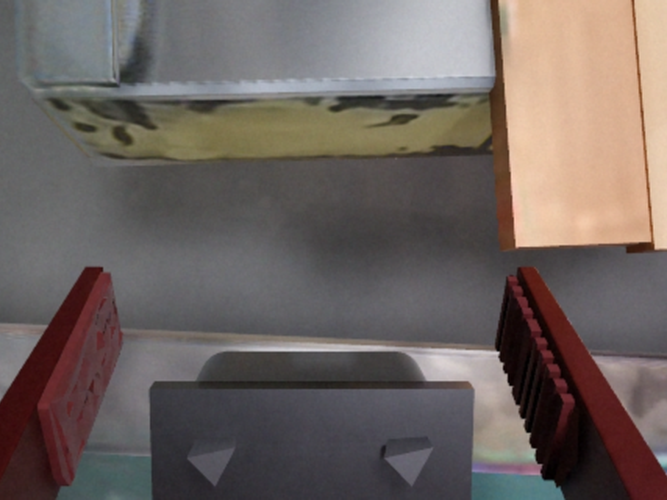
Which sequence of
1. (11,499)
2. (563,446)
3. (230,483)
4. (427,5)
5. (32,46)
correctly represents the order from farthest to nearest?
(427,5), (32,46), (563,446), (11,499), (230,483)

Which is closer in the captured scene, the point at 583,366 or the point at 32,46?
the point at 583,366

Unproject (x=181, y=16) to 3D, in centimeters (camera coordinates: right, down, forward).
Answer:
(-5.3, -8.1, 23.7)

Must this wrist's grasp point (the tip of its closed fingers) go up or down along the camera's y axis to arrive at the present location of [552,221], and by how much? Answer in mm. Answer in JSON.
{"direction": "up", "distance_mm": 23}

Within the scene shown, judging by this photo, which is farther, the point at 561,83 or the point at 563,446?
the point at 561,83

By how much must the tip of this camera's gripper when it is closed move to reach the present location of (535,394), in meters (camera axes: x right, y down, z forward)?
(0.045, 0.015, -0.024)

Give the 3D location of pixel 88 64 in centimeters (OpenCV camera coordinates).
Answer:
(-8.1, -6.1, 22.2)

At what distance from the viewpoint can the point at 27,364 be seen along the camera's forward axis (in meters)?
0.124

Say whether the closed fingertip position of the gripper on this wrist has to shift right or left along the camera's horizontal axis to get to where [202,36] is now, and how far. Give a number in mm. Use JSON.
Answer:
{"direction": "left", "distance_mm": 40}

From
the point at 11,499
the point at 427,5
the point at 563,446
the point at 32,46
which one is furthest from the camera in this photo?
the point at 427,5

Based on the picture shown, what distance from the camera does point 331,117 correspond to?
10.63 inches

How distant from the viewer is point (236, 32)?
0.238m

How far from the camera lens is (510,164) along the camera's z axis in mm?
233

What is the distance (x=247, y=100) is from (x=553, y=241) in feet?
0.385

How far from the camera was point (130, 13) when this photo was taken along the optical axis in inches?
9.27

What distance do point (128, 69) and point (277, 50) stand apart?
0.052 m

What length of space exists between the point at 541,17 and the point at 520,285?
0.410 ft

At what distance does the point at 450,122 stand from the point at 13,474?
0.726ft

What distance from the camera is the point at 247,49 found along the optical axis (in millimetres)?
237

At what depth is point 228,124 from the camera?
27.1cm

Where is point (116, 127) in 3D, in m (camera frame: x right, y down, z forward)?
(-0.086, -0.048, 0.267)

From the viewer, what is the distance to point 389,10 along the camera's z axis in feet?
0.798

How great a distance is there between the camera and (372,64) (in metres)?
0.240

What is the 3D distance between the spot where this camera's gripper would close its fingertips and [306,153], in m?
0.170

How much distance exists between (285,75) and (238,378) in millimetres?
188

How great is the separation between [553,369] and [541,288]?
1.00 inches
